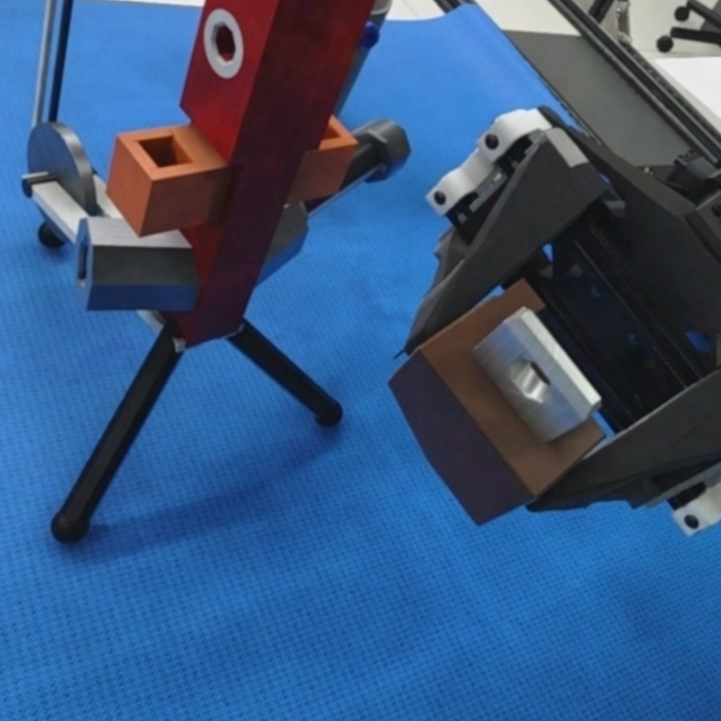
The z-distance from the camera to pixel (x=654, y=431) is 253 mm.
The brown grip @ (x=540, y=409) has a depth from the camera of 220 mm.
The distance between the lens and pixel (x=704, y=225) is 291 mm.
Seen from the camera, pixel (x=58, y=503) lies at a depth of 354 mm.
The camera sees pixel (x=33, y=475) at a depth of 358 mm.
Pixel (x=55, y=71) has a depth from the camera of 379 mm.
